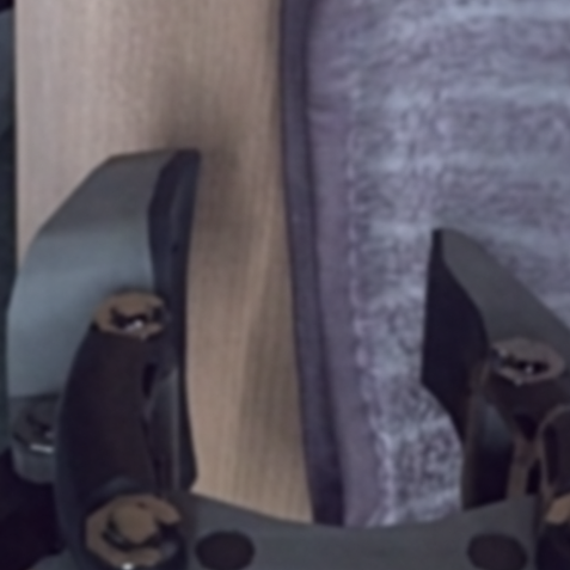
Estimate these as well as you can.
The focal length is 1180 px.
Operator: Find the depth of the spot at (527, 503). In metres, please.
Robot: 0.122 m.
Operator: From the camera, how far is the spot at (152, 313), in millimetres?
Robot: 137 mm.
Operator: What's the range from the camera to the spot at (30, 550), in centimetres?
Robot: 14.3 cm.
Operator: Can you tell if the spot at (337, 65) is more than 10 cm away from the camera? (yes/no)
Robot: Yes.
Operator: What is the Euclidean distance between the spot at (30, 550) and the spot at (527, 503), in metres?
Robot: 0.059 m.
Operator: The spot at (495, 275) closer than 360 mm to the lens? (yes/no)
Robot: Yes.
